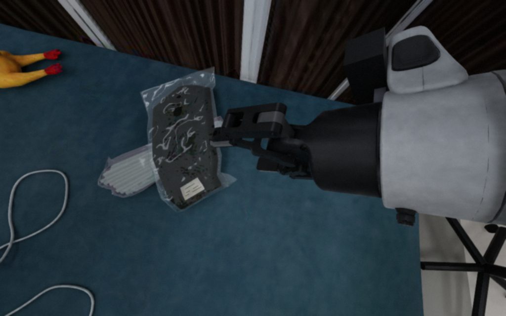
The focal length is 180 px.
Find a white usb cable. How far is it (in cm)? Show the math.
Location: (12, 195)
Edges: (8, 212), (55, 221)
Span in the image = √((55 - 8)² + (221 - 212)²) = 48 px
True span ≈ 8.2 cm
Distance from the camera = focal length × true span / span in the image = 180 × 8.2 / 48 = 30.7 cm
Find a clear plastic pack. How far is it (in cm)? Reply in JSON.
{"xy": [137, 169], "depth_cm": 33.0}
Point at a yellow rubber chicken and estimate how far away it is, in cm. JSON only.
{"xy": [11, 61], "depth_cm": 35.5}
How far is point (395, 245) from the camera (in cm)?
36.0
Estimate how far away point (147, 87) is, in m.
0.403
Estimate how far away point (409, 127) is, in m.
0.097
